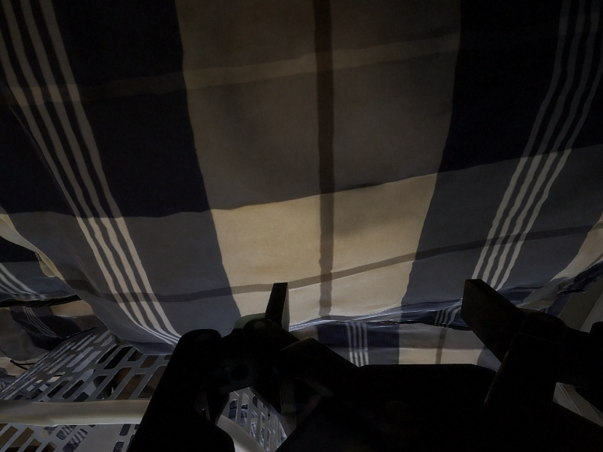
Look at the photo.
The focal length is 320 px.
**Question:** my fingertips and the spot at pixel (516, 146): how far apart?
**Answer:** Around 152 mm, I'd say.

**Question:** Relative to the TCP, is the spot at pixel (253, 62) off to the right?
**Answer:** No

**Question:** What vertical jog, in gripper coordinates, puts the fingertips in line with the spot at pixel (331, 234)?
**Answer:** The gripper should go 11 mm up.

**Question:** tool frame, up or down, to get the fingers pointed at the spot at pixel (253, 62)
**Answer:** It's up.

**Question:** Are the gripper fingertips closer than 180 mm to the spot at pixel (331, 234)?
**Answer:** Yes

